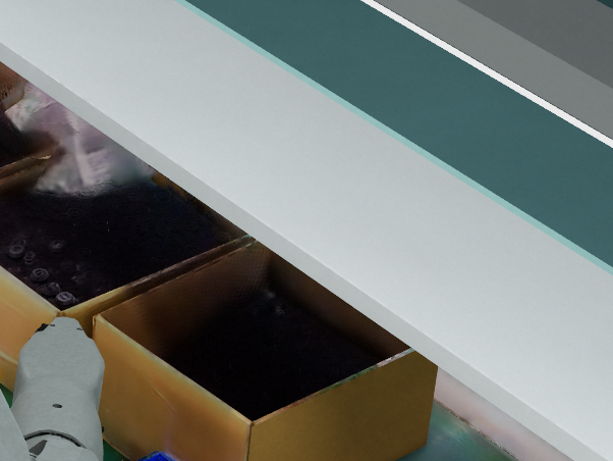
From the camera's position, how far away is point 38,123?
319.7 cm

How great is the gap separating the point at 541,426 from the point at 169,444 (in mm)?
735

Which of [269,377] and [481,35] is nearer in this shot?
[481,35]

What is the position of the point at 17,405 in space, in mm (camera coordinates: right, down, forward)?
(-291, 176, 2387)

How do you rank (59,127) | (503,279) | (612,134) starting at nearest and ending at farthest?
(612,134) → (503,279) → (59,127)

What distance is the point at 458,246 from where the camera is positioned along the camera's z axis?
2.54 meters

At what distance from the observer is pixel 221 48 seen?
2.85m

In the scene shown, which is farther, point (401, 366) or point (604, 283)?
point (401, 366)

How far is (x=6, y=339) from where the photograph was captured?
3.07 metres

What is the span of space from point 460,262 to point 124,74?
511mm

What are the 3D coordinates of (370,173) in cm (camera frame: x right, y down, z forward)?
(7.1, -6.3, 264.6)

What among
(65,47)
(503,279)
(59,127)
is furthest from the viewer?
(59,127)

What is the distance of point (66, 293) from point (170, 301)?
136 mm

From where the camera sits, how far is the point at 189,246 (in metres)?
3.15

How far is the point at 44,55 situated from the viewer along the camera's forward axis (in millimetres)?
2804

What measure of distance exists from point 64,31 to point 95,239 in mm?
377

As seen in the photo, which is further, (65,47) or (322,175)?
(65,47)

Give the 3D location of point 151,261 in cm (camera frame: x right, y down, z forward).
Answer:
(-20.4, 4.1, 310.9)

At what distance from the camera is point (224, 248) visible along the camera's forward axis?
10.227 feet

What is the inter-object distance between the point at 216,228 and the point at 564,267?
770mm

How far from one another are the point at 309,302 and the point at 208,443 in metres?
0.33

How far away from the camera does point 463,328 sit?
2.42m

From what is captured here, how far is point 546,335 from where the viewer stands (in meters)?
2.42
